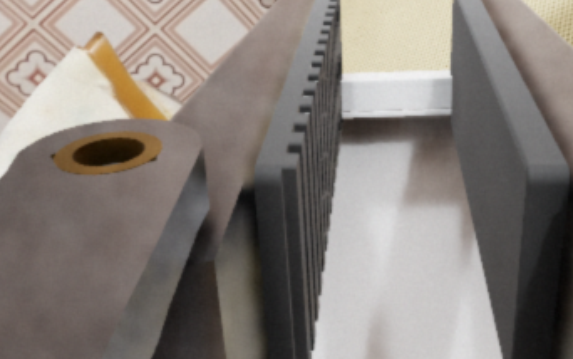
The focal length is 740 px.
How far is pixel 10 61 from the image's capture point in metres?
1.461

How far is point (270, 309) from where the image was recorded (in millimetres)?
59

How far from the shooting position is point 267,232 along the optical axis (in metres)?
0.055

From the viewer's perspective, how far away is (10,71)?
147.1 cm

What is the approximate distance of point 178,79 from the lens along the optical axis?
60.36 inches

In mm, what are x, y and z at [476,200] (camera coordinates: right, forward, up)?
(21, 80, -2)

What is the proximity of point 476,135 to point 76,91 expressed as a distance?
0.721 metres

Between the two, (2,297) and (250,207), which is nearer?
(2,297)

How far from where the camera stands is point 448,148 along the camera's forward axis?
11.8 centimetres

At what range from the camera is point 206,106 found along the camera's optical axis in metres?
0.063

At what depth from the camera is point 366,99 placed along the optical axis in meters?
0.112

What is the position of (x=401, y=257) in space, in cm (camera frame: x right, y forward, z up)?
(2.0, 12.4, -1.3)

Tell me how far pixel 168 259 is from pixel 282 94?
34 mm

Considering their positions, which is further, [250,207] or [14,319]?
[250,207]

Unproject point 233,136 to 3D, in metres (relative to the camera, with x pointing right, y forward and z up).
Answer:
(-0.004, 0.057, 0.003)

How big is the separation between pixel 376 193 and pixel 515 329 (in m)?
0.066

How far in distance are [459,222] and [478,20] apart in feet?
0.141

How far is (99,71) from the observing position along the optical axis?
77.8cm

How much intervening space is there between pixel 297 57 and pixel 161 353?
0.137 feet
